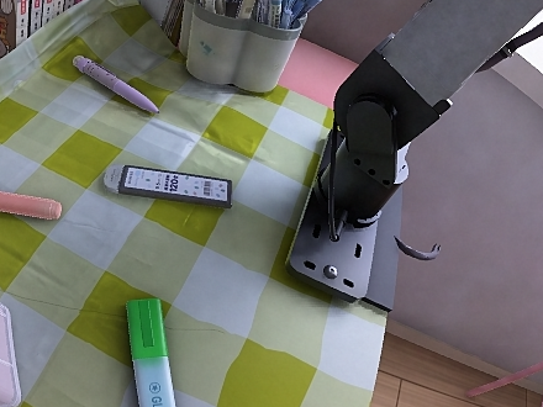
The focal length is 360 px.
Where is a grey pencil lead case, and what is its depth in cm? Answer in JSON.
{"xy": [191, 194], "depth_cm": 29.4}
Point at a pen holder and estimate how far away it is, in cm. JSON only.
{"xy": [205, 45], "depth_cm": 35.4}
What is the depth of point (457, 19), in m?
0.157
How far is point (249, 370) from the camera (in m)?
0.225
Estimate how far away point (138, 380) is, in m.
0.197
